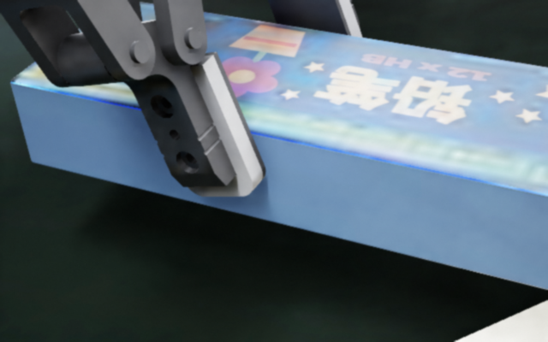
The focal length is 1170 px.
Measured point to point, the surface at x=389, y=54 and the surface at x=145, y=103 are 72 mm apart.
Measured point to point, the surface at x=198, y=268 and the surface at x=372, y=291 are 54 mm apart.
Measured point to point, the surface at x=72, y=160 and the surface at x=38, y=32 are 77 mm apart.
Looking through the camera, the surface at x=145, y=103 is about 283 mm away.
